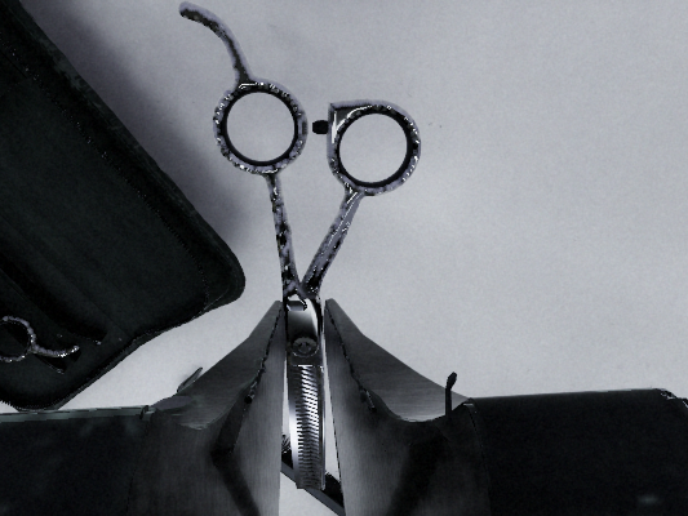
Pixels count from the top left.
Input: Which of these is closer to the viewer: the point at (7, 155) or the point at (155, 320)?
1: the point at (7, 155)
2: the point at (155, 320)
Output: 1
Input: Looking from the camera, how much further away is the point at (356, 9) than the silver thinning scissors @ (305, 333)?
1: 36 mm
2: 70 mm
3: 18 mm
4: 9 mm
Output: 2
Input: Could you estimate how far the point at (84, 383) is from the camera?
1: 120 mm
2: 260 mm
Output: 2
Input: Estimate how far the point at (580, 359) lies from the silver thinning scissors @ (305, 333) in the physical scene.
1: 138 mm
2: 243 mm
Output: 2
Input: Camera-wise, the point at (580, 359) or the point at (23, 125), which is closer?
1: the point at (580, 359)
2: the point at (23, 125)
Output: 2
